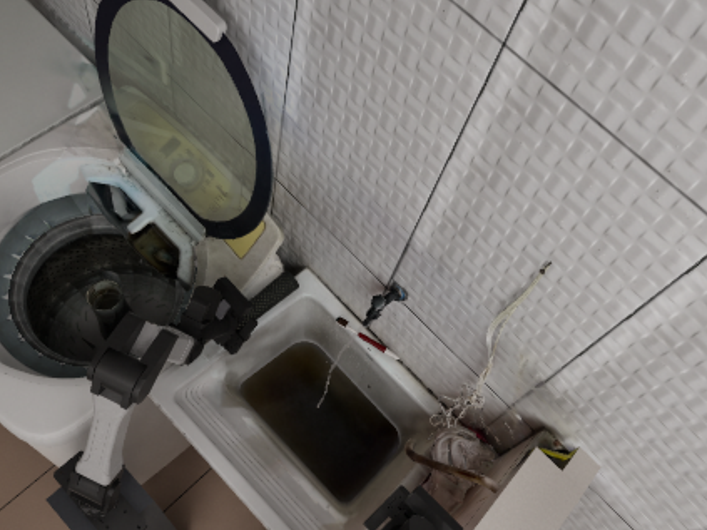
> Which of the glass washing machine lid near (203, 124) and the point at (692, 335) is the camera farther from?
the glass washing machine lid near (203, 124)
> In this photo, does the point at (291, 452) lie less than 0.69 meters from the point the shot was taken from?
nope
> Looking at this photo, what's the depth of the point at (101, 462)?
about 1.19 meters
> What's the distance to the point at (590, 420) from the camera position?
about 1.23 meters
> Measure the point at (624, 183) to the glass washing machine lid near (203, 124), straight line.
about 0.89 meters
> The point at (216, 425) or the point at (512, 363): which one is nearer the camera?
the point at (512, 363)
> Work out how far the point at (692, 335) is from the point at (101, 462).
about 0.95 meters
